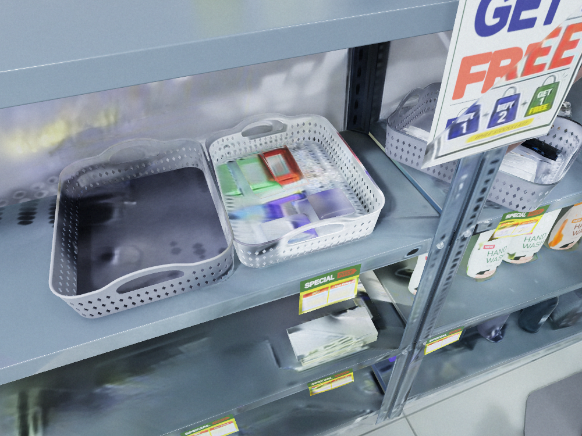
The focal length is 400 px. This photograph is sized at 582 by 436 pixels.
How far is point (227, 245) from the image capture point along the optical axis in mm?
692

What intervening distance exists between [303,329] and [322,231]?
13.86 inches

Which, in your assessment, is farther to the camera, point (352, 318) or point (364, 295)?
point (364, 295)

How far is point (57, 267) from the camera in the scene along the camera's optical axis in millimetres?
602

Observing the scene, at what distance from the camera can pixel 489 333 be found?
1.375 metres

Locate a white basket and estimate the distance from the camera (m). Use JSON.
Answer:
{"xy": [244, 216], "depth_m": 0.744}

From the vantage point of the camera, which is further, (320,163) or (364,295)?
(364,295)

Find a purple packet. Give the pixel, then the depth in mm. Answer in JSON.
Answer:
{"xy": [330, 205], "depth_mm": 728}

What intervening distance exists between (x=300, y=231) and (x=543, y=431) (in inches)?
47.13

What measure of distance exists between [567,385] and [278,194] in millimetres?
1271

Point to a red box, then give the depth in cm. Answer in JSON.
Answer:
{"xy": [289, 168], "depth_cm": 83.5}

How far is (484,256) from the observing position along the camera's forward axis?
1.038m

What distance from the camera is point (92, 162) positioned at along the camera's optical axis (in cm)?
78.6

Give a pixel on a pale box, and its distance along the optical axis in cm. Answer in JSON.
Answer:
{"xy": [319, 335], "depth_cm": 95.3}

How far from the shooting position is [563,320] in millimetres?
1392

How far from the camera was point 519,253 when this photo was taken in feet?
3.612

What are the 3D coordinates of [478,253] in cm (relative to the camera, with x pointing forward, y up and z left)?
(103.6, -9.0, -48.0)

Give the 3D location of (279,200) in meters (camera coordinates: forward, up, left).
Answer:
(0.772, 0.033, 0.022)

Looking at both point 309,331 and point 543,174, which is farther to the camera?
point 309,331

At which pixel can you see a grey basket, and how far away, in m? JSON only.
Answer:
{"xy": [165, 233], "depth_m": 0.718}

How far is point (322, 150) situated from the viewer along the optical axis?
2.910 ft

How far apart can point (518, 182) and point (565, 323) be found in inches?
39.88

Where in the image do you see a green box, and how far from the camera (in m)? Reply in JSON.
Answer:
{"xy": [262, 177], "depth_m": 0.808}
